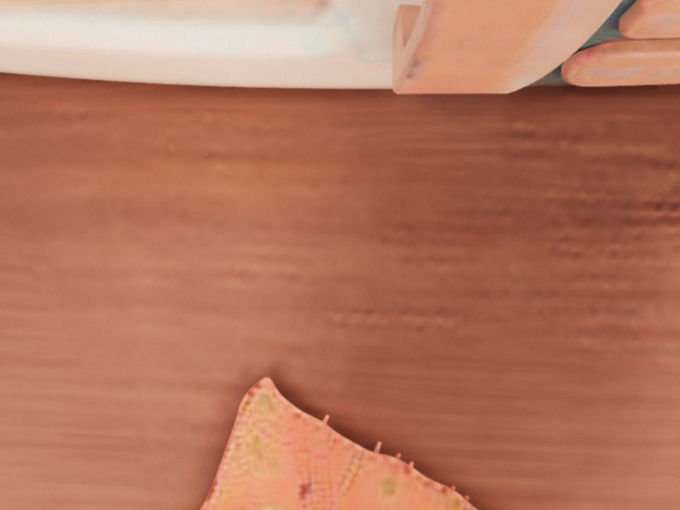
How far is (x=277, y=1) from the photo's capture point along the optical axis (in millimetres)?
156

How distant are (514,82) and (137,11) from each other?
79 mm

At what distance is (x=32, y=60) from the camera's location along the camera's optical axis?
17.0 centimetres

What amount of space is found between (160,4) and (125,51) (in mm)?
14

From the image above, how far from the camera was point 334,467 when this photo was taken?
17.0cm

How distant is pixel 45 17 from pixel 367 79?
0.238 ft

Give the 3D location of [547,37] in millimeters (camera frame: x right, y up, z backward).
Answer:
(31, 33, -113)

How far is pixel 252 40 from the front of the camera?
160 millimetres

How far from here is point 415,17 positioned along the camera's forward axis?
14.5 centimetres

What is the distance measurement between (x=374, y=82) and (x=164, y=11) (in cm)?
5.1

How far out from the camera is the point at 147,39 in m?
0.160

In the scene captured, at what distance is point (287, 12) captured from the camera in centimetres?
15.6

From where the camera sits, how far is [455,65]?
12.6cm

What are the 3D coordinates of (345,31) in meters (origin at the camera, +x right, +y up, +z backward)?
(0.001, 0.047, -0.158)

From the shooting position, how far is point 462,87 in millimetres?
146

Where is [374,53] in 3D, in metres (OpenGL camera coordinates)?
(0.007, 0.044, -0.164)

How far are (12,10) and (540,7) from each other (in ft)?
0.363
